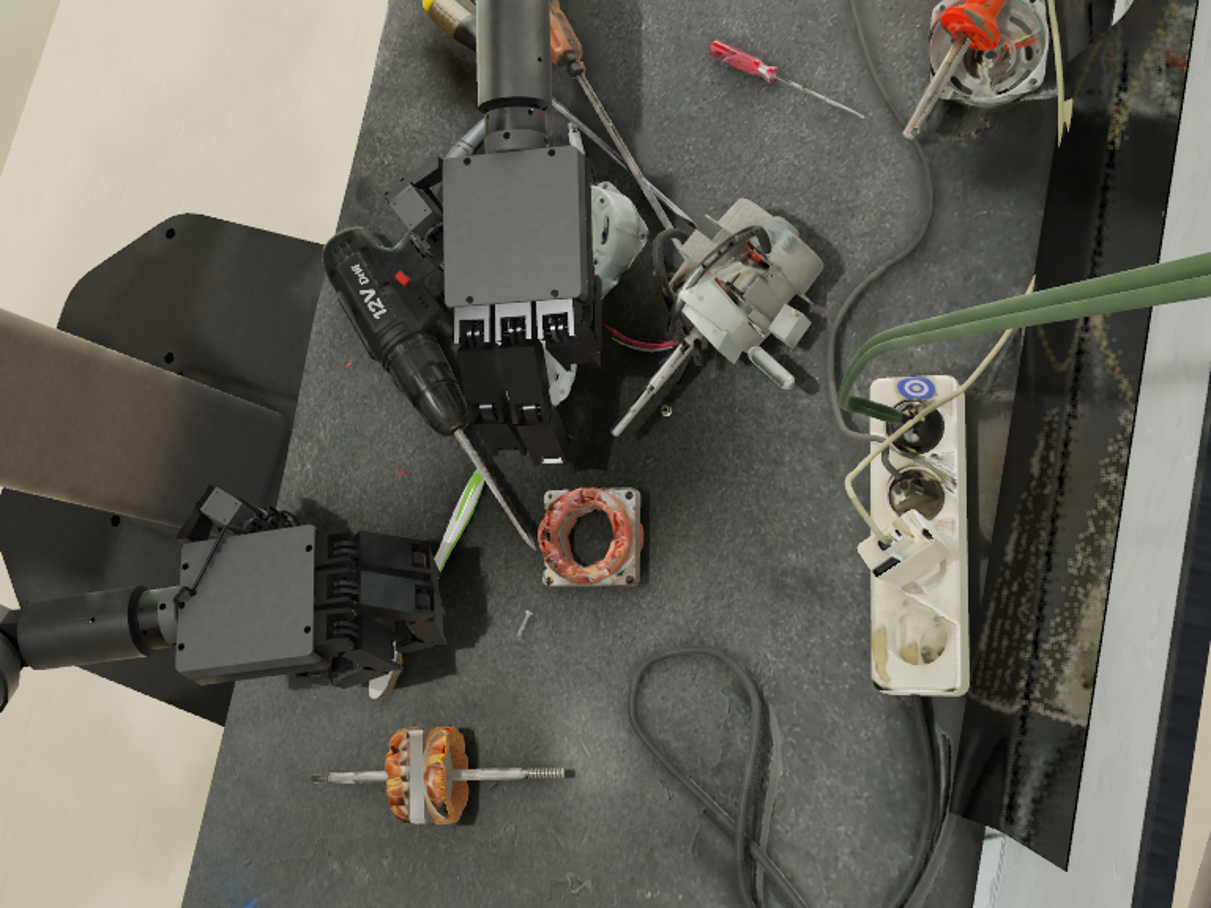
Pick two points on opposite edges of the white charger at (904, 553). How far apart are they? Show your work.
True size ≈ 4.6 cm
Edges: (873, 574), (936, 532)
Apparent size = √((936 - 873)² + (574 - 532)²) = 76 px
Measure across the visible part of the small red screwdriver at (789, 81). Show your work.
True size ≈ 13.2 cm
Edges: (710, 45), (865, 117)
Apparent size = √((865 - 710)² + (117 - 45)²) = 171 px
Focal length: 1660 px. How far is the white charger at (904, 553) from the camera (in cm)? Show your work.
Distance = focal length × true size / apparent size = 1660 × 4.6 / 76 = 100.5 cm
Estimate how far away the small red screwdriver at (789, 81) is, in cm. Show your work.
Distance = focal length × true size / apparent size = 1660 × 13.2 / 171 = 128.1 cm
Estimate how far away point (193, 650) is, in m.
1.132
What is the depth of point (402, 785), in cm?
117.4
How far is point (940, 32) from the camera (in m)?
1.173
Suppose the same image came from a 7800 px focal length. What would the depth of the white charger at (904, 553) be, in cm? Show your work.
Distance = focal length × true size / apparent size = 7800 × 4.6 / 76 = 472.1 cm
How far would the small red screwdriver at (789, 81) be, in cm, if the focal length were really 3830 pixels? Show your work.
Distance = focal length × true size / apparent size = 3830 × 13.2 / 171 = 295.6 cm
